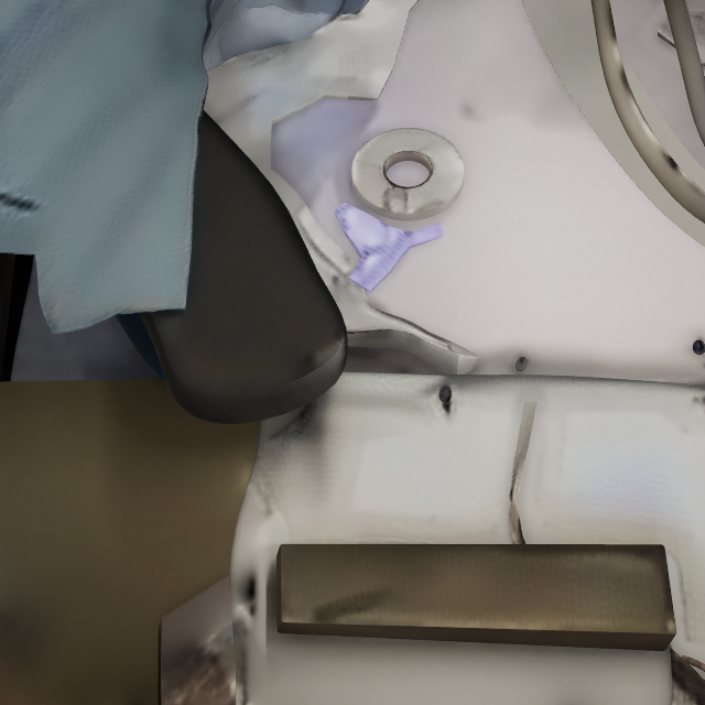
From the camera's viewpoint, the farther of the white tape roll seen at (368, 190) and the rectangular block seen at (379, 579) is the white tape roll.
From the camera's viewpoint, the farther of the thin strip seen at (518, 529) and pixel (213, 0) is pixel (213, 0).
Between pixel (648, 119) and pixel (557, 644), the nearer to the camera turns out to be pixel (557, 644).
